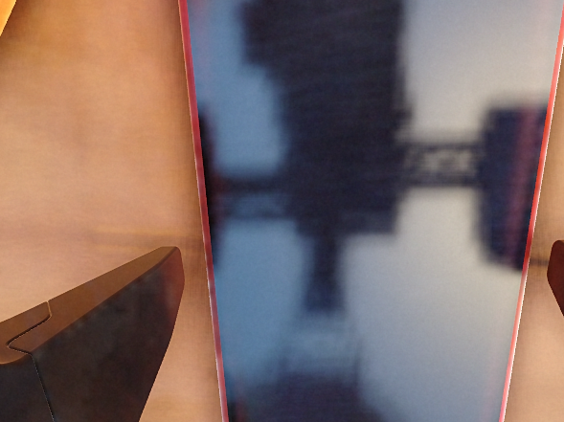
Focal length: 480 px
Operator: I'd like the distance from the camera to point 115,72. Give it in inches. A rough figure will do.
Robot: 4
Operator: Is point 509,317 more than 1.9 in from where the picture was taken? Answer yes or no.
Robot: yes
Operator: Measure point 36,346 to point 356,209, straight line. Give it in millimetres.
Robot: 67
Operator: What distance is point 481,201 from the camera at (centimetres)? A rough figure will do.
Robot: 10
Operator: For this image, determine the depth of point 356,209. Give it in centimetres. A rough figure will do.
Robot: 11
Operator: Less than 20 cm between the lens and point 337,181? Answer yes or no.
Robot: yes
